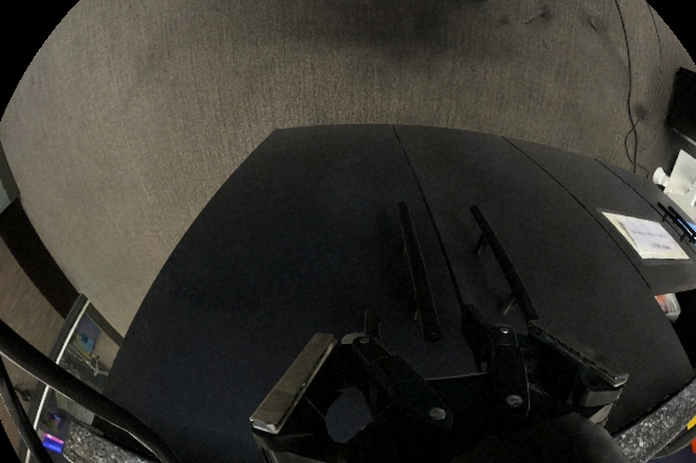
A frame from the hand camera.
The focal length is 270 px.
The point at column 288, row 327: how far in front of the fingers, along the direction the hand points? approx. 24 millimeters
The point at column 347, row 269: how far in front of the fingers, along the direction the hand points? approx. 80 millimeters
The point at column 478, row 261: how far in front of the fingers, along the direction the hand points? approx. 92 millimeters
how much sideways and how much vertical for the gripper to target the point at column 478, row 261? 77 millimeters to the right, then 16 millimeters up
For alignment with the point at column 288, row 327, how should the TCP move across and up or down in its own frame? 95 millimeters to the left, then 21 millimeters down
